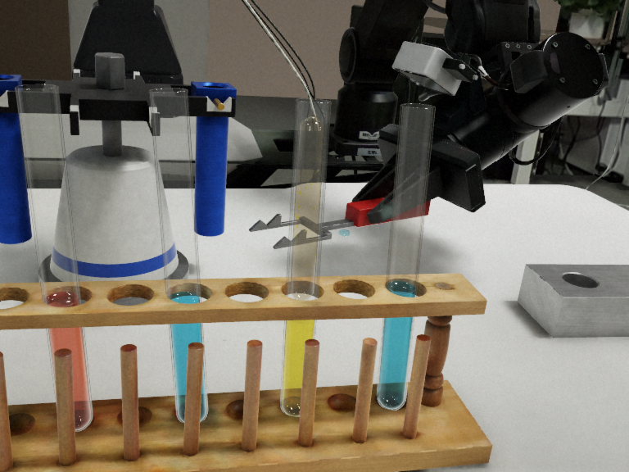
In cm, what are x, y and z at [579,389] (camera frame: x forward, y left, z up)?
(43.0, -17.7, -10.3)

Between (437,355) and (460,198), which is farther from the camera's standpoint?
(460,198)

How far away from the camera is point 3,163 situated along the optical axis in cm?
45.3

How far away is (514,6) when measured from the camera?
569 mm

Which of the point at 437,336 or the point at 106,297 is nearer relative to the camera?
the point at 106,297

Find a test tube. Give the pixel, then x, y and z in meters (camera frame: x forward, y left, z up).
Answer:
(45, 198), at (0.287, 0.120, 0.017)

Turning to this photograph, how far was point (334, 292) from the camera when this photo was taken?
340 mm

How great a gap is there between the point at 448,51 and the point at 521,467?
30.1 cm

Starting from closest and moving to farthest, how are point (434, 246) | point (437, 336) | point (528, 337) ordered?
1. point (437, 336)
2. point (528, 337)
3. point (434, 246)

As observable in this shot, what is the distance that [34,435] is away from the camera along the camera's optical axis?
0.32 meters

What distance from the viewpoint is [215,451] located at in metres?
0.33

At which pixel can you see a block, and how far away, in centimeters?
(604, 297), 48.5 centimeters

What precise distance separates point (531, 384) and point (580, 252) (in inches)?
11.11

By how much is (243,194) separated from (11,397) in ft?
1.35

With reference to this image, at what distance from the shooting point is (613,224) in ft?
2.50

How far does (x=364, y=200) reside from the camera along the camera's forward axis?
530 mm

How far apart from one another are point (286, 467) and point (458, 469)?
0.10 m

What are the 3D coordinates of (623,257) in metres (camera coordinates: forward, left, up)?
(0.664, -0.320, -0.022)

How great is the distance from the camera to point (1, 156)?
1.481 feet
